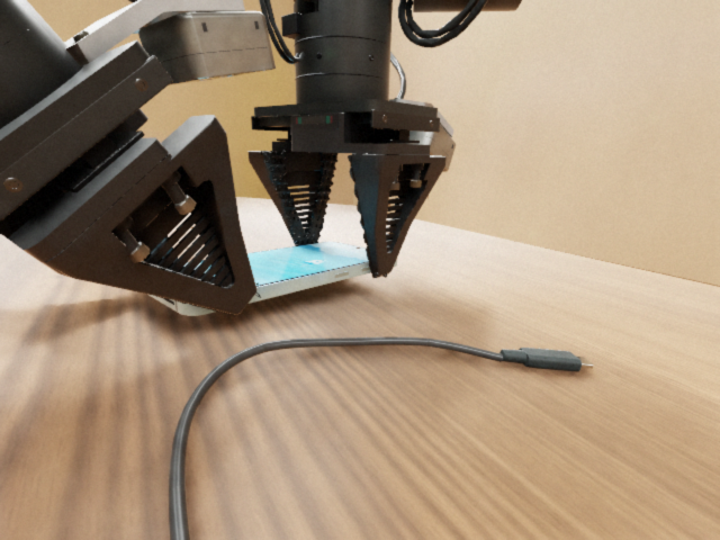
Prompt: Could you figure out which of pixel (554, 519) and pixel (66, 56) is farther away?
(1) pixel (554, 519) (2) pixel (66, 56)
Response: (2) pixel (66, 56)

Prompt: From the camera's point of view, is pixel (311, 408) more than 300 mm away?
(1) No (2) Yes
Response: (1) No

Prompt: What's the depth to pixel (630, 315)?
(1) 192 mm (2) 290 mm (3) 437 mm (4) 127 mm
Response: (2) 290 mm

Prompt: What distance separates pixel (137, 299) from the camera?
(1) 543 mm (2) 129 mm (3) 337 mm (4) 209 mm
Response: (4) 209 mm

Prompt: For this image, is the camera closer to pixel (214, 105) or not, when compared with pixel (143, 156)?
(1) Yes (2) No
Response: (2) No

